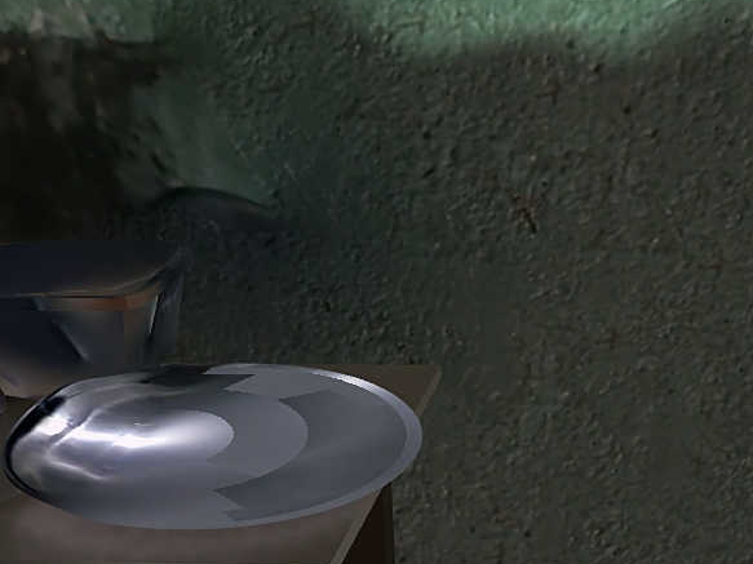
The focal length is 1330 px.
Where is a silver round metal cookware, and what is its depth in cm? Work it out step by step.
Pixel: (273, 465)
Endpoints: (4, 446), (420, 446)
Size in the image = 420 − 4 = 416 px
Actual size ≈ 28.1 cm
Depth = focal length × actual size ÷ size in the image = 1330 × 28.1 ÷ 416 = 89.8 cm
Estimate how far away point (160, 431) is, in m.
0.959
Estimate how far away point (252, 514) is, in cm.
81.6
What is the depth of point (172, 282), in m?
1.084
